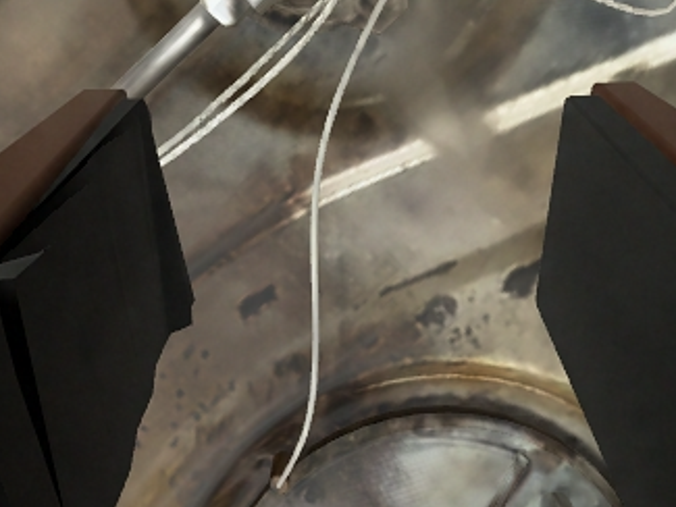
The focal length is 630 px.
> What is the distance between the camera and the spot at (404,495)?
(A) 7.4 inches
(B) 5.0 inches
(A)
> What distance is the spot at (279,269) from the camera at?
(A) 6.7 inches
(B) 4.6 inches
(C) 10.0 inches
(A)
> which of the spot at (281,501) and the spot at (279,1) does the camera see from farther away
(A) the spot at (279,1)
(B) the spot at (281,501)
(B)
